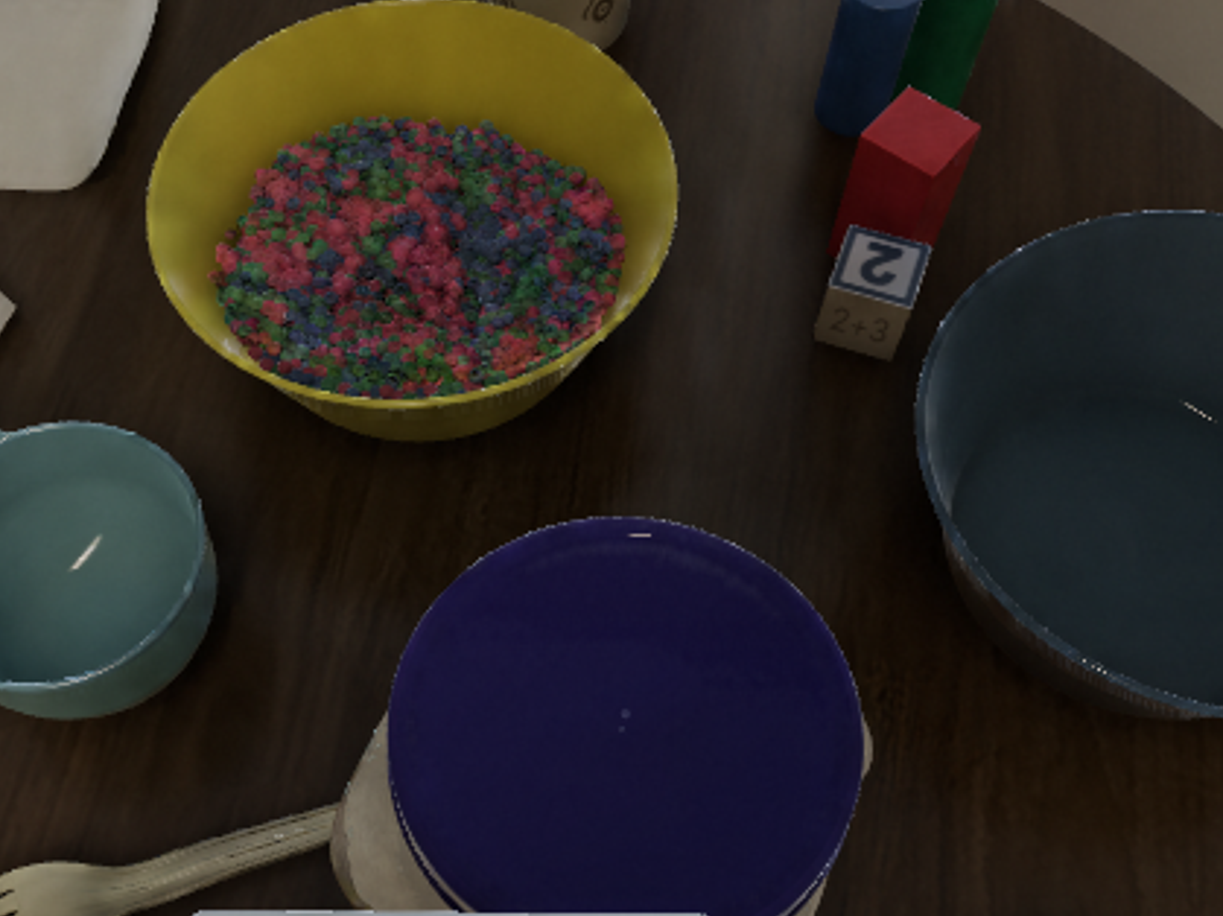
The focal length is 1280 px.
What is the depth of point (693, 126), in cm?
51.8
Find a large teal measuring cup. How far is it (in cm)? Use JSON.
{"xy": [94, 602], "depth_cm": 43.6}
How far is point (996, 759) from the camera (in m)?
0.40
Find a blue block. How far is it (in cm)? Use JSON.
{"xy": [871, 45], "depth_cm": 47.3}
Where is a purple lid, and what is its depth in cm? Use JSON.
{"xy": [591, 637], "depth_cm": 25.6}
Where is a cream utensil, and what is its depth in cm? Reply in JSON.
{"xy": [45, 897], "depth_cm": 38.1}
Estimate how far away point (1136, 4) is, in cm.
94.6
